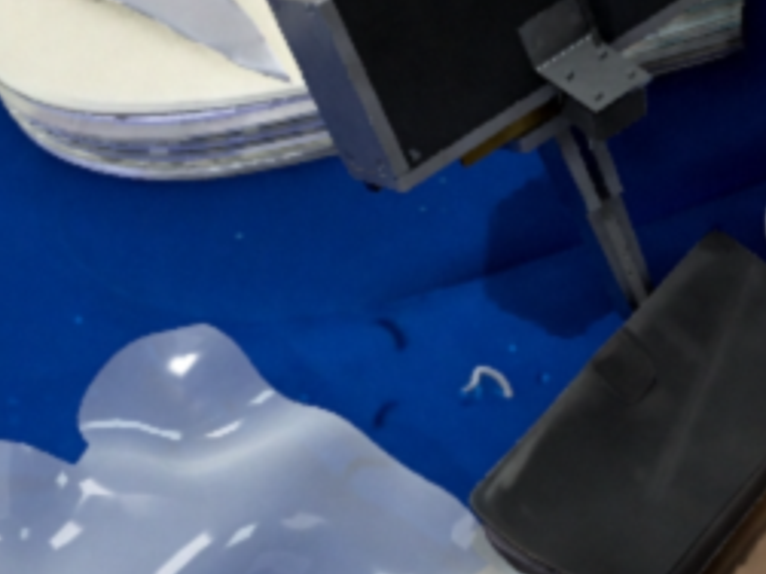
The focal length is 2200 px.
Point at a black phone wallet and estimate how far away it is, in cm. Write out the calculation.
Position in the image: (660, 486)
Edges: (586, 365), (756, 502)
Size in the image = √((756 − 586)² + (502 − 365)²) = 218 px
Actual size ≈ 8.3 cm
Depth = focal length × actual size ÷ size in the image = 2200 × 8.3 ÷ 218 = 83.8 cm
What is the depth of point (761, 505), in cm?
84.9
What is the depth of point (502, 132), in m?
0.810
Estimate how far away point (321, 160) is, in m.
0.954
